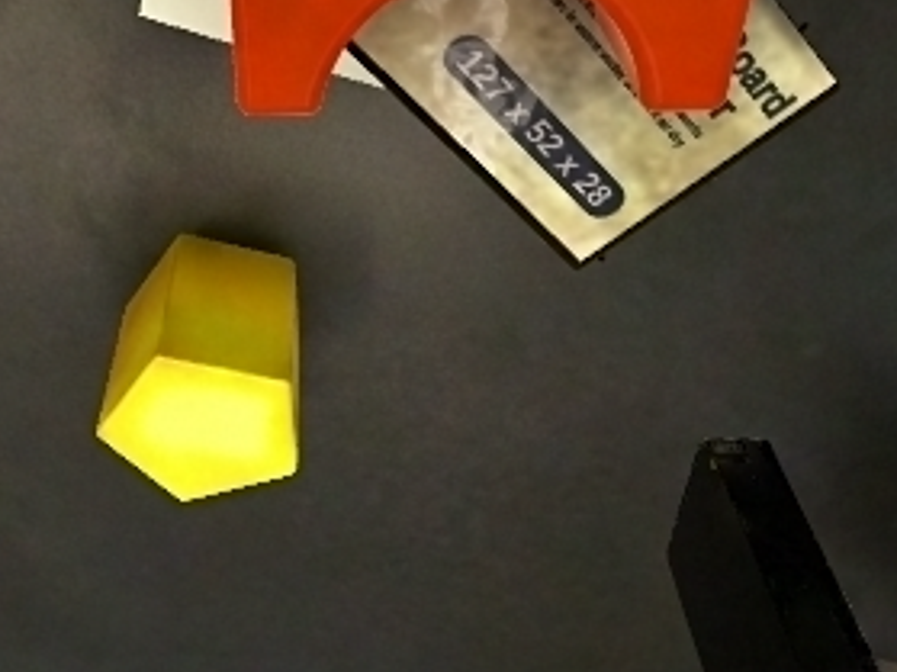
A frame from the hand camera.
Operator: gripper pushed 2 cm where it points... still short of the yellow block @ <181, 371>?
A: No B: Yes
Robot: B
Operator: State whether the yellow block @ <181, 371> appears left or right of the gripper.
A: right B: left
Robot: B
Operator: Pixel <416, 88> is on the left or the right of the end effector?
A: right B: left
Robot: A
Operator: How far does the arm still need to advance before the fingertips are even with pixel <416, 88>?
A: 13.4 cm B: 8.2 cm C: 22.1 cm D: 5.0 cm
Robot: D
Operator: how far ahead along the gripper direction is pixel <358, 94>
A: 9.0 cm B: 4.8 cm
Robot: A
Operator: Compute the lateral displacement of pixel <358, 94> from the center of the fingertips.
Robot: Right: 0.7 cm
